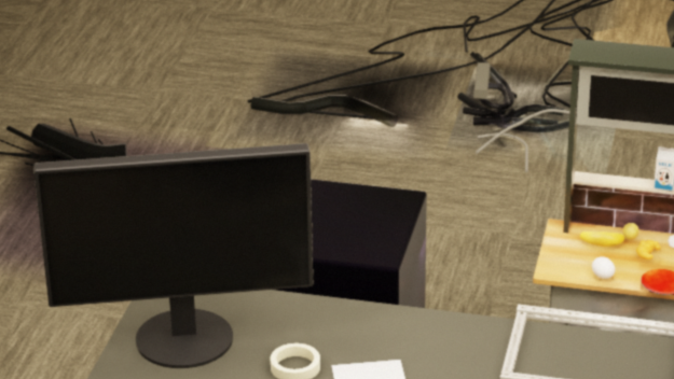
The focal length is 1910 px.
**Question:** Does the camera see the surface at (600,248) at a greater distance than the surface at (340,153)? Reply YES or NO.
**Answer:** NO

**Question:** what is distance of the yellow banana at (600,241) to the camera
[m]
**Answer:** 4.13

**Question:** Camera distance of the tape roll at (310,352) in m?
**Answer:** 3.85

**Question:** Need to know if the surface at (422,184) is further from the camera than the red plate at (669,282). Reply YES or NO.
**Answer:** YES

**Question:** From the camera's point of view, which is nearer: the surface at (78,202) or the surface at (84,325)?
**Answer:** surface at (78,202)

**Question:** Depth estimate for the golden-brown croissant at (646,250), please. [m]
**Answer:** 4.10

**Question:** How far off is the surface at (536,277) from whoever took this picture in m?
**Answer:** 4.05

